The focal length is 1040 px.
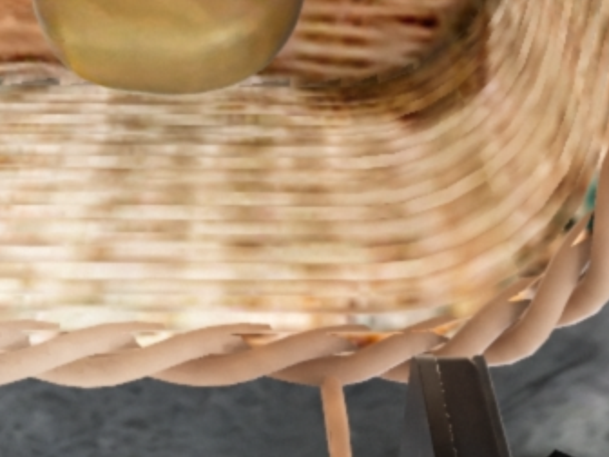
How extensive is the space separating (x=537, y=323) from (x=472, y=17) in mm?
113

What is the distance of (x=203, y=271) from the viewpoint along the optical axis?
0.659ft

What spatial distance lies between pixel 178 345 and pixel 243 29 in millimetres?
78

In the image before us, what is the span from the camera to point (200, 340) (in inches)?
7.16

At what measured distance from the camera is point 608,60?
0.569 ft

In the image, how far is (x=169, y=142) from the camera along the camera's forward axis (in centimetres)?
24.6

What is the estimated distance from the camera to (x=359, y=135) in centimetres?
24.9

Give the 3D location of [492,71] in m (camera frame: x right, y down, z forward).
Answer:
(0.042, -0.035, 0.241)

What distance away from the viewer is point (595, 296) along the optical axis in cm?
17.5

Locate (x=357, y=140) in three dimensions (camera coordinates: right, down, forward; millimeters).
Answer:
(13, -21, 248)

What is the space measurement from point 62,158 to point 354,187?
0.219 feet

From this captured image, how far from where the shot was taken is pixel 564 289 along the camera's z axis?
17.6cm

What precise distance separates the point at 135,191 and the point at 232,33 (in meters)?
0.040

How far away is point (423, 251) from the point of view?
0.678ft

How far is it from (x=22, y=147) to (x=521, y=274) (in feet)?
0.394

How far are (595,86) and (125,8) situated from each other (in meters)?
0.094

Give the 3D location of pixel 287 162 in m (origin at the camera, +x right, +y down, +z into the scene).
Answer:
(-0.004, -0.015, 0.239)

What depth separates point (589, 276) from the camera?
17.4cm
